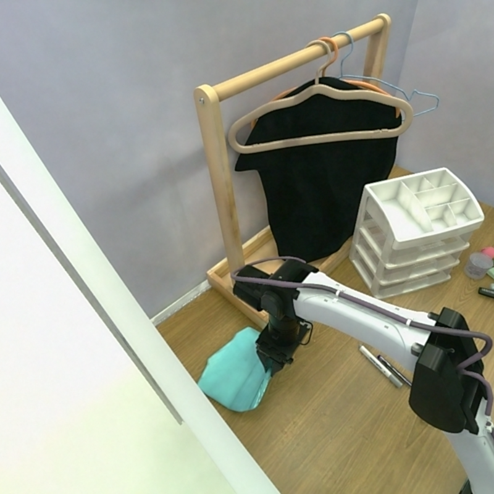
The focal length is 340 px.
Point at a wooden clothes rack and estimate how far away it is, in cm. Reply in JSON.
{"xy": [220, 178], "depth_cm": 62.1}
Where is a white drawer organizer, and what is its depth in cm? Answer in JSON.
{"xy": [404, 215], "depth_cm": 84.2}
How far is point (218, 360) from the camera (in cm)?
80.2
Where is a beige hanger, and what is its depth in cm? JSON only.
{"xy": [314, 88], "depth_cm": 70.1}
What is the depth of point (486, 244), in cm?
103.8
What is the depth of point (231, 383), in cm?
76.5
